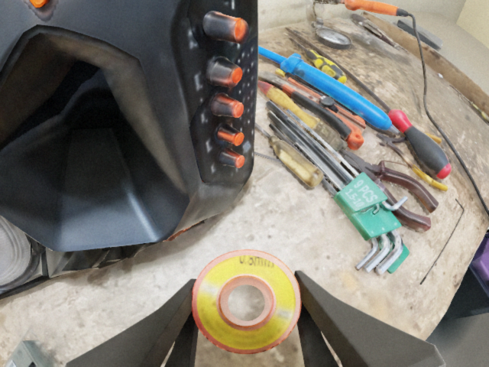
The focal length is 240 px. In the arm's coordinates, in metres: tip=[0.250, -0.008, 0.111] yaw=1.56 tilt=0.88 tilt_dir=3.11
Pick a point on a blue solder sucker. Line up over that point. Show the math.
Blue solder sucker: pixel (381, 121)
Where the gripper would land: (244, 295)
Offset right in the picture ≈ 0.181 m
Offset up in the picture ≈ 0.184 m
Picture right, in the arm's axes = (cos(yaw), sin(yaw)) = (cos(1.56), sin(1.56)) = (0.011, 1.000)
Picture up, in the arm's axes = (-sin(yaw), cos(yaw)) = (-1.000, 0.011)
Move = offset right × picture right + offset up × picture up = 0.181 × (0.011, 1.000) + 0.184 × (-1.000, 0.011) = (-0.182, 0.183) m
Goal = tip + move = (0.250, -0.008) + (-0.182, 0.183) = (0.068, 0.175) m
Distance to move = √((-0.182)² + 0.183²) = 0.258 m
Lined up before moving (within 0.02 m)? 0.258 ≥ 0.02, so no
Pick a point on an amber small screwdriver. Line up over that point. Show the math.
Amber small screwdriver: pixel (302, 164)
Where the gripper would land: (244, 295)
Offset right in the picture ≈ 0.062 m
Offset up in the picture ≈ 0.119 m
Picture right, in the arm's axes = (cos(yaw), sin(yaw)) = (cos(1.56), sin(1.56)) = (0.011, 1.000)
Picture up, in the arm's axes = (-sin(yaw), cos(yaw)) = (-1.000, 0.011)
Move = offset right × picture right + offset up × picture up = 0.062 × (0.011, 1.000) + 0.119 × (-1.000, 0.011) = (-0.118, 0.063) m
Goal = tip + move = (0.250, -0.008) + (-0.118, 0.063) = (0.132, 0.055) m
Distance to move = √((-0.118)² + 0.063²) = 0.134 m
Lined up before moving (within 0.02 m)? 0.134 ≥ 0.02, so no
